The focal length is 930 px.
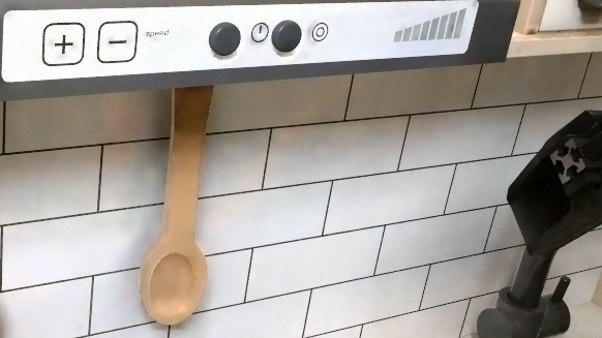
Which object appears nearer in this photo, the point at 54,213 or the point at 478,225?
the point at 54,213

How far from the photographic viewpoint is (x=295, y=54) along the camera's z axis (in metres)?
0.353

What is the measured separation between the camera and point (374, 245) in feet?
1.934

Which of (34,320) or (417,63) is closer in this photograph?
(417,63)

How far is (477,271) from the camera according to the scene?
2.173ft

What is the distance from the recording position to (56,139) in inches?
16.96

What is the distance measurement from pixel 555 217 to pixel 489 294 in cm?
39.3

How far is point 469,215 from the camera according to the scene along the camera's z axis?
2.066 ft

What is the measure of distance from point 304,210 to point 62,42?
0.873 feet

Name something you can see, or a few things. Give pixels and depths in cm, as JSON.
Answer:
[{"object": "wooden spoon", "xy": [164, 275], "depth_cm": 47.9}, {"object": "tap spout", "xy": [532, 281], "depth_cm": 63.7}]

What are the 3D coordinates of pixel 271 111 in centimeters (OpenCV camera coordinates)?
(-1.6, -3.1, 49.7)

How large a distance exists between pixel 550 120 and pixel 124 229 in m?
0.309

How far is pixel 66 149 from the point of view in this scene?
436 millimetres

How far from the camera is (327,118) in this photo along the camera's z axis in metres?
0.522

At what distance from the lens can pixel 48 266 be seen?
457 mm

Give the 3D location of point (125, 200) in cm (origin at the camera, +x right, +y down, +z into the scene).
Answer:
(-8.9, 1.6, 46.7)

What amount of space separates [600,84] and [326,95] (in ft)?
0.759

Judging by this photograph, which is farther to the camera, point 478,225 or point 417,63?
point 478,225
